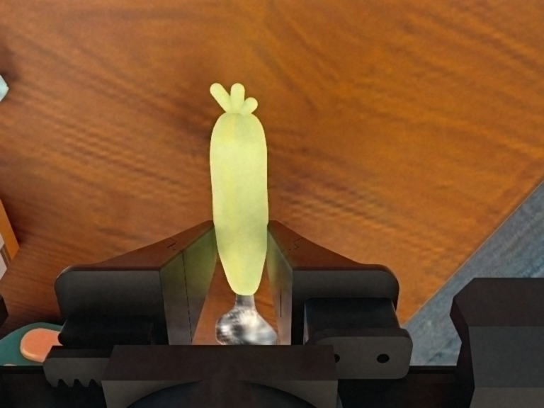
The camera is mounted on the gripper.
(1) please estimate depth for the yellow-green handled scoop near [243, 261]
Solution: 203 mm.
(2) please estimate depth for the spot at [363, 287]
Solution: 135 mm.
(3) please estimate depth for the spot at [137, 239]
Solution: 261 mm.
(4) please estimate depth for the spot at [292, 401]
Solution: 102 mm.
